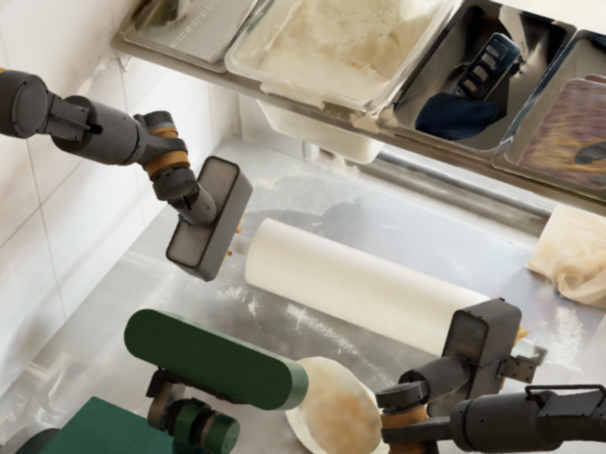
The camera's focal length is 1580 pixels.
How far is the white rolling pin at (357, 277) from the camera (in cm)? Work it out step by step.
Physical span ≈ 9.0 cm
Edge pixels: (342, 319), (366, 253)
Apparent span = √((366 - 342)² + (319 - 253)²) = 70 px
Depth = focal length × physical span / apparent span = 1580 × 9.0 / 70 = 203.1 cm
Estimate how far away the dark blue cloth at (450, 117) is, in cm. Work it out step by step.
Physical span ≈ 8.0 cm
Edge pixels: (420, 111), (489, 125)
Apparent span = √((489 - 420)² + (125 - 111)²) = 70 px
Depth = focal length × physical span / apparent span = 1580 × 8.0 / 70 = 180.6 cm
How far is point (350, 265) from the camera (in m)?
2.01
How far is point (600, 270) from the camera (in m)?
2.03
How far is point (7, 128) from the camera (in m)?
1.56
